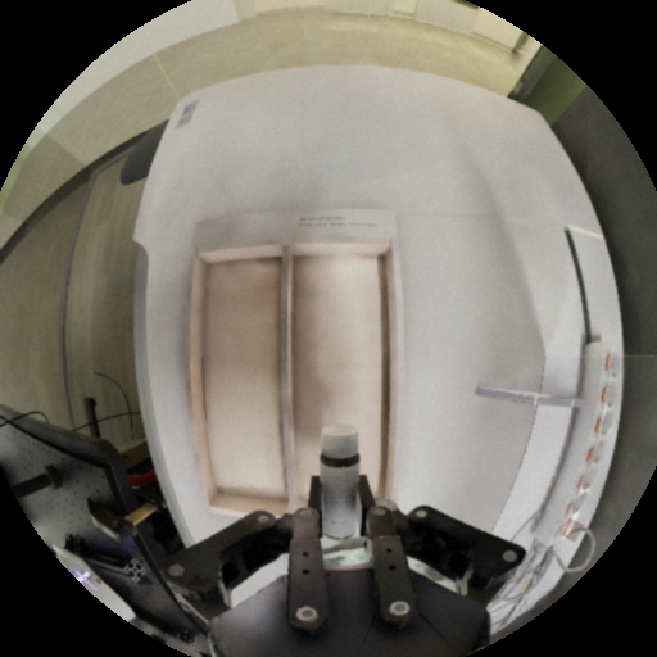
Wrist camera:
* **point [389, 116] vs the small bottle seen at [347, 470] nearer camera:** small bottle seen at [347, 470]
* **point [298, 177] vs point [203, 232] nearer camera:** point [203, 232]
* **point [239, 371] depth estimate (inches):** 8
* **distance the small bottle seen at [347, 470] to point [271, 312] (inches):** 6
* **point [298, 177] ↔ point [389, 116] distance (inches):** 7
